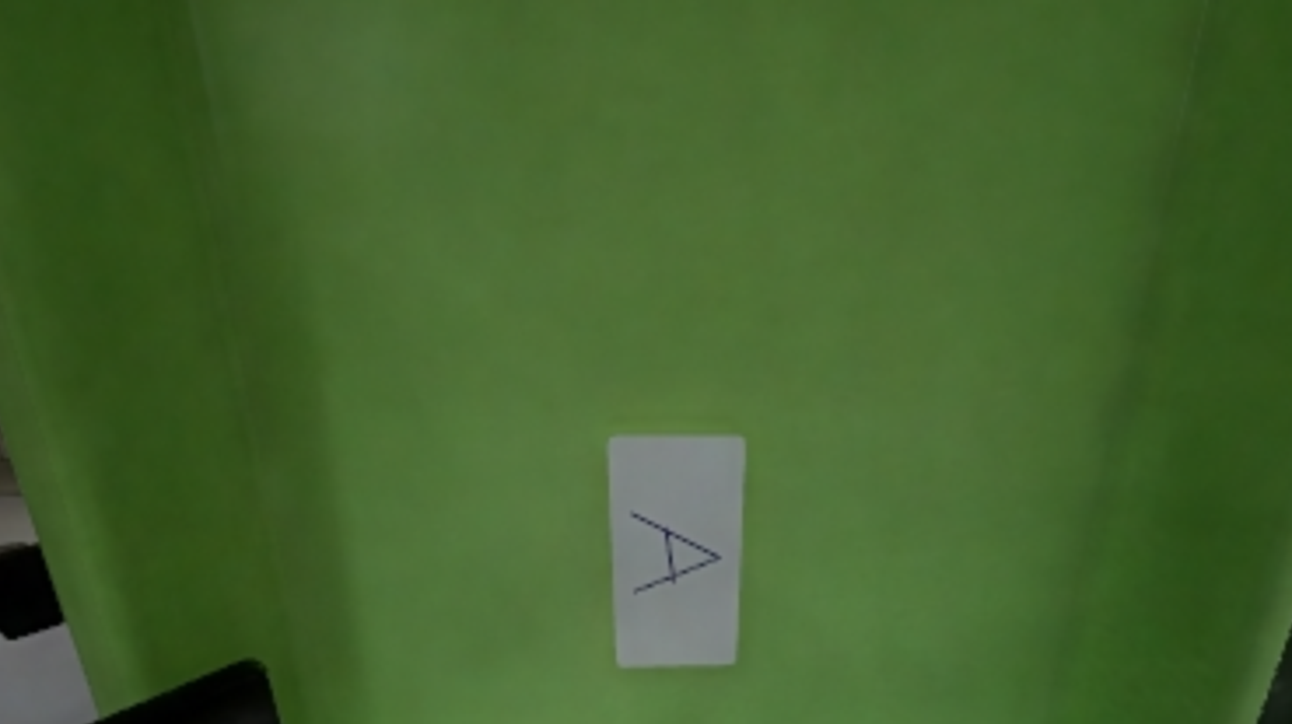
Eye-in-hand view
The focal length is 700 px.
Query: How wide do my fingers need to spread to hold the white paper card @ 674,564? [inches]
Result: 1.4 in
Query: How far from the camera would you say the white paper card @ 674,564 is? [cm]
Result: Around 19.9 cm.
